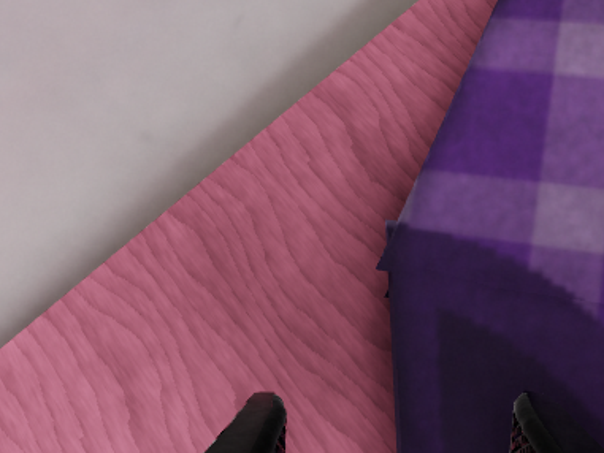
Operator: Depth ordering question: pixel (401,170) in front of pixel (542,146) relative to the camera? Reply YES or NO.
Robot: NO
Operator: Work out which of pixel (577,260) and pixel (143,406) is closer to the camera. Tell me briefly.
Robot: That would be pixel (577,260).
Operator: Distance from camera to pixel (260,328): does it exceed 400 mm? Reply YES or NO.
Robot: NO
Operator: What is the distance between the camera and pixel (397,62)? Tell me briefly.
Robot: It's about 184 mm away.
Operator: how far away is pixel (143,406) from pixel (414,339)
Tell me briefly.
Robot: Roughly 65 mm.
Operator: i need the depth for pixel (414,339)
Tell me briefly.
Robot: I'd say 147 mm.
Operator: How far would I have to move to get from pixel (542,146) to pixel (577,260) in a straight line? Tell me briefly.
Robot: Around 26 mm, point to point.
